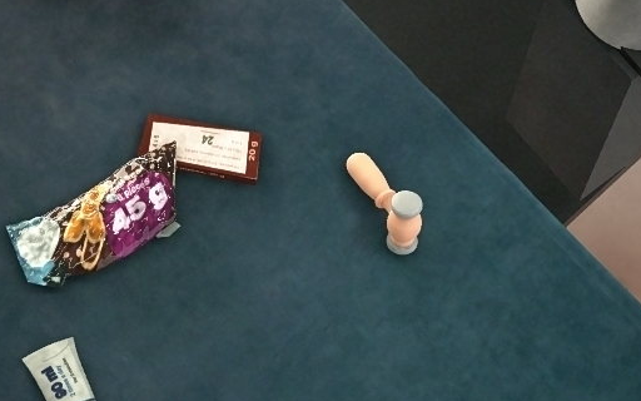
What is the depth value of the toy hammer located at (x=402, y=226)?
(A) 51.1 ft (B) 8.5 ft (C) 15.5 ft (D) 28.1 ft
=> (B)
Camera-to-pixel (x=617, y=135) range?
(A) 9.6 ft (B) 4.4 ft
=> (A)
Please give distance of pixel (x=612, y=65) from the toy hammer located at (x=402, y=226).
(A) 1.1 ft (B) 0.6 ft
=> (A)
